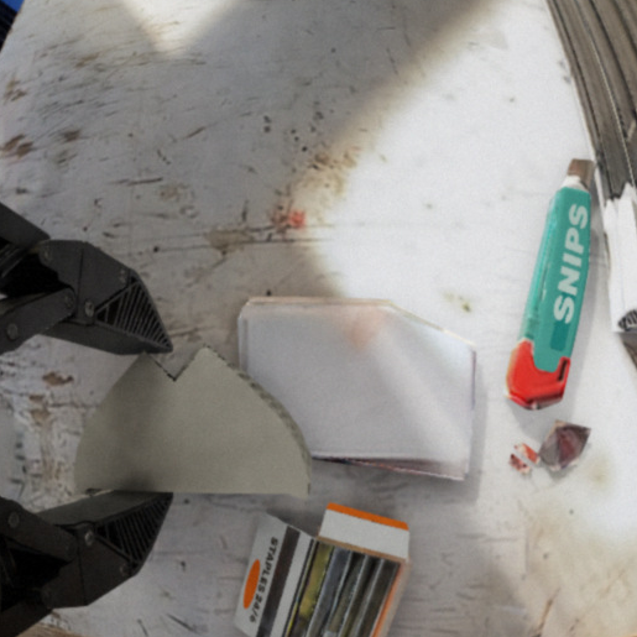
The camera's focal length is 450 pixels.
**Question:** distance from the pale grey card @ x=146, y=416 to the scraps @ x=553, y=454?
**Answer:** 18.9 cm

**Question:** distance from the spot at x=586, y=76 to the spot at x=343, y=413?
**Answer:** 24.0 cm

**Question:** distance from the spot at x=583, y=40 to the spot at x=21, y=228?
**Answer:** 29.3 cm

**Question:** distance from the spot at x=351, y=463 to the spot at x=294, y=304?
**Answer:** 7.8 cm

